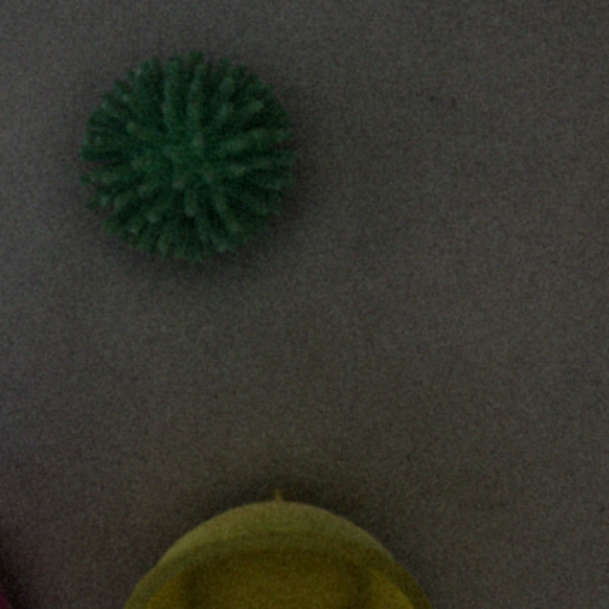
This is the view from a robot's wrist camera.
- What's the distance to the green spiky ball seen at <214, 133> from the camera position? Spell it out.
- seventy-one millimetres
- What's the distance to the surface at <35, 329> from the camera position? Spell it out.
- ninety-seven millimetres
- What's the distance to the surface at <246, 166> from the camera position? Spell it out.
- seventy-three millimetres
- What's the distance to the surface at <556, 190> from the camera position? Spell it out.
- one hundred seven millimetres
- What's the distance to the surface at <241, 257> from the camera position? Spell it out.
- one hundred one millimetres
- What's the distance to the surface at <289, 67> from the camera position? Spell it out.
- one hundred three millimetres
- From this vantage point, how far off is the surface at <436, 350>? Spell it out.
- one hundred four millimetres
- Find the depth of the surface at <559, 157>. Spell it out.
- one hundred seven millimetres
